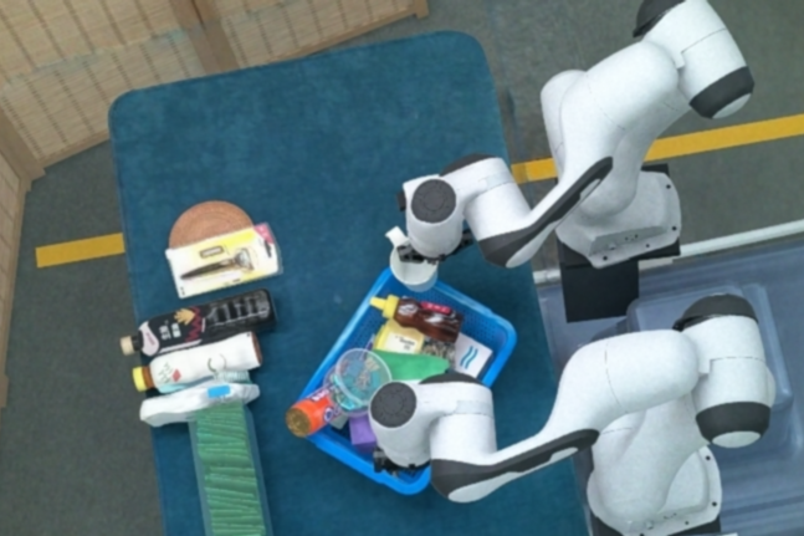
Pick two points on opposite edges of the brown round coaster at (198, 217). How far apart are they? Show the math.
Actual size ~ 13.2 cm
Edges: (171, 229), (241, 210)
Size in pixels = sqrt((241 - 171)**2 + (229 - 210)**2) = 73 px
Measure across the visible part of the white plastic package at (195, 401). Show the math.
Actual size ~ 21.4 cm
Edges: (140, 417), (254, 384)
Size in pixels = sqrt((254 - 140)**2 + (417 - 384)**2) = 119 px
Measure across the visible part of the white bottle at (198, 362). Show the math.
Actual size ~ 21.2 cm
Edges: (143, 376), (259, 347)
Size in pixels = sqrt((259 - 143)**2 + (376 - 347)**2) = 120 px
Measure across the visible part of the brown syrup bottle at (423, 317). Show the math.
Actual size ~ 11.4 cm
Edges: (396, 308), (459, 329)
Size in pixels = sqrt((459 - 396)**2 + (329 - 308)**2) = 66 px
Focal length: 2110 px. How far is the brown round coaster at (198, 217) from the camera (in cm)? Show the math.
Depth = focal length * actual size / size in pixels = 2110 * 13.2 / 73 = 381.5 cm
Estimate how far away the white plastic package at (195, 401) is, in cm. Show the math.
Depth = focal length * actual size / size in pixels = 2110 * 21.4 / 119 = 379.4 cm
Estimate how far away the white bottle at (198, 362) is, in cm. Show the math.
Depth = focal length * actual size / size in pixels = 2110 * 21.2 / 120 = 372.8 cm
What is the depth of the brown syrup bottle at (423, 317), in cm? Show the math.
Depth = focal length * actual size / size in pixels = 2110 * 11.4 / 66 = 364.5 cm
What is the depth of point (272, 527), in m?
3.64
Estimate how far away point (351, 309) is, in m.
3.76
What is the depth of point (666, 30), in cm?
313.3
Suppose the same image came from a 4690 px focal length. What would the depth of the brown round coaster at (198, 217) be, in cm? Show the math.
Depth = focal length * actual size / size in pixels = 4690 * 13.2 / 73 = 848.1 cm
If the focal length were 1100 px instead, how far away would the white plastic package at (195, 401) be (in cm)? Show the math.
Depth = focal length * actual size / size in pixels = 1100 * 21.4 / 119 = 197.8 cm
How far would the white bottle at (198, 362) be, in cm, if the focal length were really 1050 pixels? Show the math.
Depth = focal length * actual size / size in pixels = 1050 * 21.2 / 120 = 185.5 cm
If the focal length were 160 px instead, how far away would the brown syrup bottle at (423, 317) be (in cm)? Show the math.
Depth = focal length * actual size / size in pixels = 160 * 11.4 / 66 = 27.6 cm
